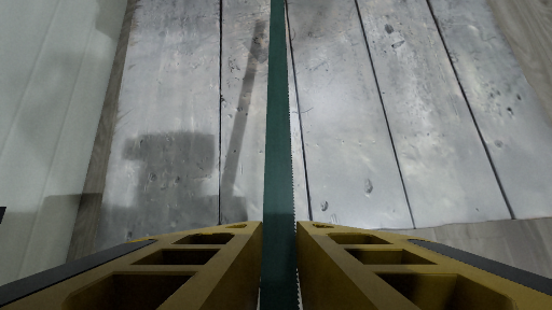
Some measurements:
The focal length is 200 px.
Prompt: camera to the surface at (134, 216) longer than camera to the green hacksaw blade seen at (277, 282)?
Response: Yes.

Prompt: Does the surface at (159, 197) appear closer to the camera than the surface at (215, 277) in this picture?
Response: No.

Prompt: What's the depth to the surface at (123, 140)? (in metres)
Response: Around 0.215 m.

Prompt: Give the depth of the surface at (360, 132) relative to the camera. (in metres)
Response: Around 0.211 m.

